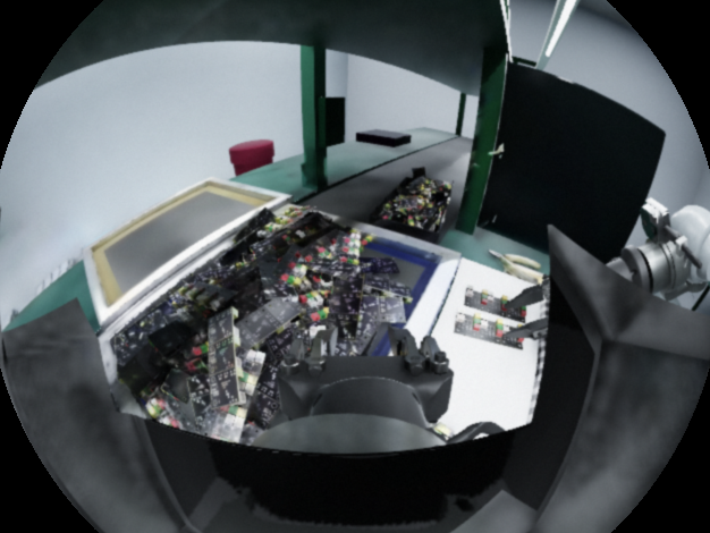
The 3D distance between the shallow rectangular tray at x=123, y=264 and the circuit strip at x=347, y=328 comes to 0.54 metres.
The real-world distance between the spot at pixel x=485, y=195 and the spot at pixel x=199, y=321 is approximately 0.59 metres.
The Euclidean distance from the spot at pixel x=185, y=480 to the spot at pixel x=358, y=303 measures 0.31 metres.
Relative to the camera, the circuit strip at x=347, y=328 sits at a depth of 0.29 metres.
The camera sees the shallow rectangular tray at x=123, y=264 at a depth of 0.41 metres.
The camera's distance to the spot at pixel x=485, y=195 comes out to 0.51 metres.
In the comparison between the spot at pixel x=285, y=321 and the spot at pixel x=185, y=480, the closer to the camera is the spot at pixel x=185, y=480.
